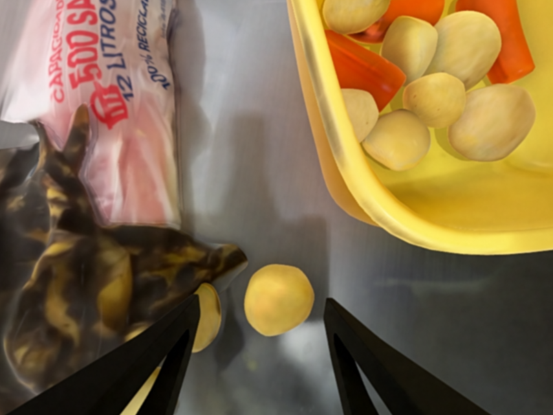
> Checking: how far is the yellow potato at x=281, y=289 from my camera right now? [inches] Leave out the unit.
4.6
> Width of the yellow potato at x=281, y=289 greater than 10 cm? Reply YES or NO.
NO
